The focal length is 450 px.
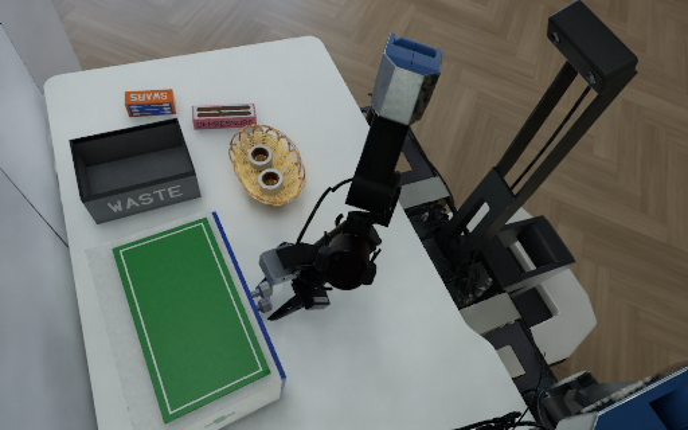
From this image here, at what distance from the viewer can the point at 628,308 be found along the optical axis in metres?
1.70

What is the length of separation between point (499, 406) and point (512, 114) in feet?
5.70

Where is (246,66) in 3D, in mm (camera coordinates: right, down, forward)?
(-218, -332, 999)

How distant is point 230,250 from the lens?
0.62m

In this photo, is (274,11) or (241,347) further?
(274,11)

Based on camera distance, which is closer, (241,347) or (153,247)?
(241,347)

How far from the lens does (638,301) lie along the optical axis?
1725mm

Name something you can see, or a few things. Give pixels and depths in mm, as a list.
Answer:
- liner (174, 269): 585 mm
- tape roll (270, 190): 802 mm
- yellow wicker basket (246, 174): 830 mm
- cabinet (143, 387): 513 mm
- waste bin (141, 164): 826 mm

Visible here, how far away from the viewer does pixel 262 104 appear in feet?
3.12

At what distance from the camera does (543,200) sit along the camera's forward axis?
1.91m

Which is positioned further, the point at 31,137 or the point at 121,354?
the point at 31,137

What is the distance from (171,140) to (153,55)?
1.40 m

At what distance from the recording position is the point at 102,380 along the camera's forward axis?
2.105ft

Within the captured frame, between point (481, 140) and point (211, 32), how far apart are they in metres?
1.37

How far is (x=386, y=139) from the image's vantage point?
0.57m

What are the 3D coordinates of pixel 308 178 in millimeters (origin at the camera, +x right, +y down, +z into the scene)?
(-69, -72, 872)

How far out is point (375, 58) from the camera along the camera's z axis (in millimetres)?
2209

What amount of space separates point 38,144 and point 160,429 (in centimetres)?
54.6
